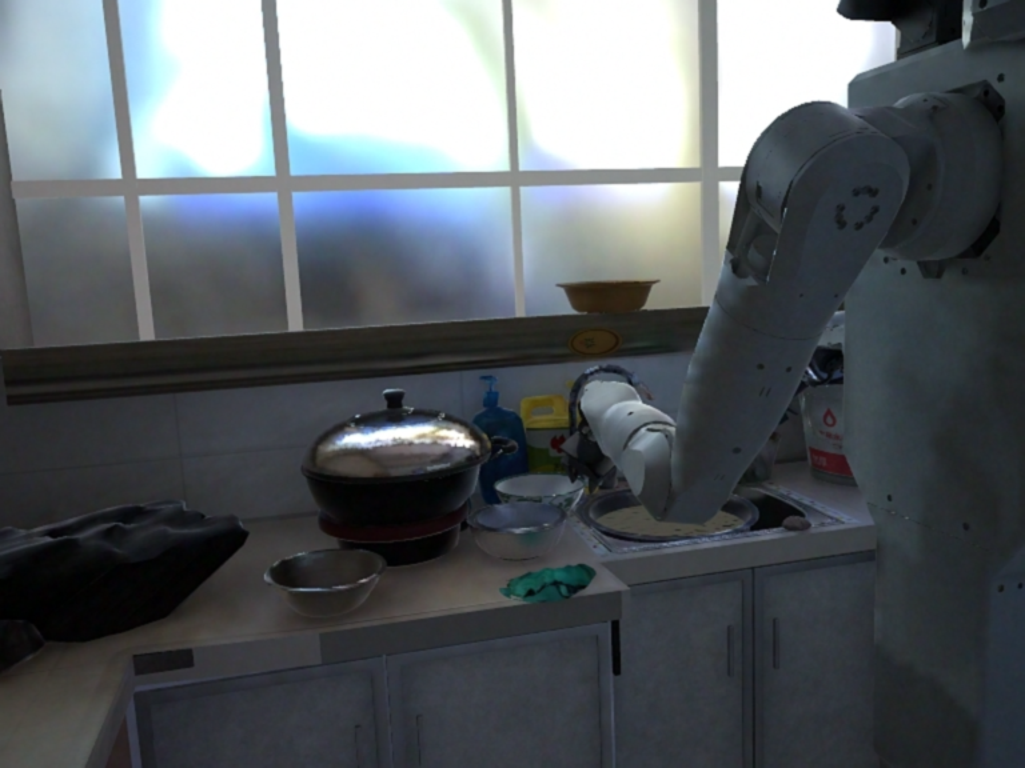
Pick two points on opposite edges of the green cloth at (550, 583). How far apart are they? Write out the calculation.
Real size ≈ 15.3 cm
Edge pixels: (499, 590), (592, 579)
Size in pixels = sqrt((592 - 499)^2 + (590 - 579)^2) = 94 px
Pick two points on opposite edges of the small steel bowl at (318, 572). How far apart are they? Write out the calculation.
Real size ≈ 15.7 cm
Edge pixels: (274, 590), (380, 575)
Size in pixels = sqrt((380 - 274)^2 + (590 - 575)^2) = 107 px
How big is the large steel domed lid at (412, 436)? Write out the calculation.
Real size ≈ 30.1 cm
Edge pixels: (316, 436), (485, 436)
Size in pixels = 485 - 316 = 169 px
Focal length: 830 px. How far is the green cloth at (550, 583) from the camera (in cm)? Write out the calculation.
Depth = focal length * real size / size in pixels = 830 * 15.3 / 94 = 135.1 cm
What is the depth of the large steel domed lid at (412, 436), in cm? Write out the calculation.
Depth = focal length * real size / size in pixels = 830 * 30.1 / 169 = 147.8 cm
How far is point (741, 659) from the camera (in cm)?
154.6
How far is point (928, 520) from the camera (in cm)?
84.0
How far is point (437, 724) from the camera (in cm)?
128.4
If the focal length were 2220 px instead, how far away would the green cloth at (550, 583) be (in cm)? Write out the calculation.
Depth = focal length * real size / size in pixels = 2220 * 15.3 / 94 = 361.3 cm
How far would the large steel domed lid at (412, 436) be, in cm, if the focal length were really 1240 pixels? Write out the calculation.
Depth = focal length * real size / size in pixels = 1240 * 30.1 / 169 = 220.9 cm
